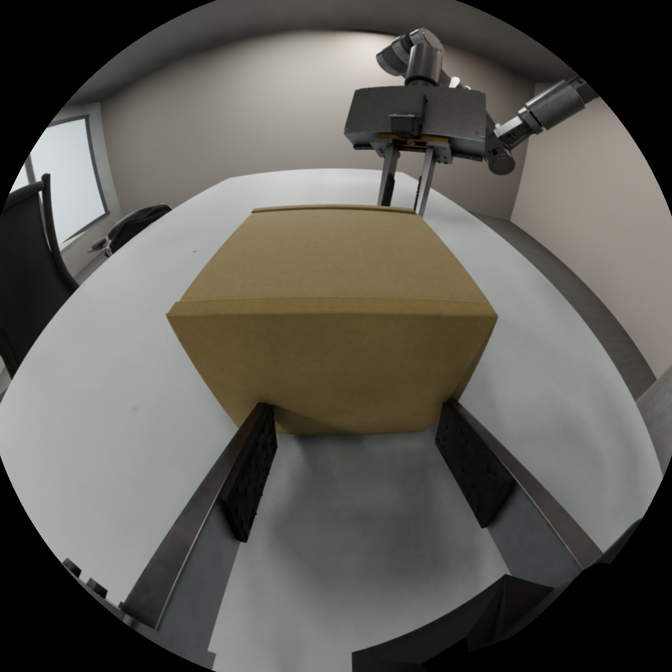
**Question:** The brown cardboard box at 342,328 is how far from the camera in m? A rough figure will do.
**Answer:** 0.07 metres

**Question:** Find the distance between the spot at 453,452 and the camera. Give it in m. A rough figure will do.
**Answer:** 0.08 metres

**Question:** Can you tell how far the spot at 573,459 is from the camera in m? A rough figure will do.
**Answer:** 0.09 metres

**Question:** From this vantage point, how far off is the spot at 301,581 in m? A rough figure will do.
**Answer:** 0.07 metres

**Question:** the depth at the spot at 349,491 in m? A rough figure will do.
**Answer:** 0.10 metres

